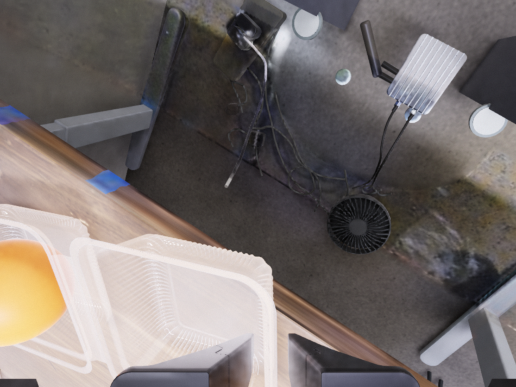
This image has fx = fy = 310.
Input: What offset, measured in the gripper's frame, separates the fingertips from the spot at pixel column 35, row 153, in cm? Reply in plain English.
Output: The move that takes the tool tip to the spot at pixel column 35, row 153, in its own frame, is 17.1 centimetres to the left, 10.1 centimetres up and 7.2 centimetres forward.
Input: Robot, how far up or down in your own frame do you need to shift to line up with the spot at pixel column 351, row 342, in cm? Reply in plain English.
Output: Looking through the wrist camera, the vertical separation between the gripper's forward line and the spot at pixel column 351, row 342 is 2.7 centimetres down.
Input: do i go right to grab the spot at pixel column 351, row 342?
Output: Yes
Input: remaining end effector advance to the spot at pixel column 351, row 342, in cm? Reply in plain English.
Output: The remaining forward travel before the fingers are even with the spot at pixel column 351, row 342 is 4.7 centimetres.
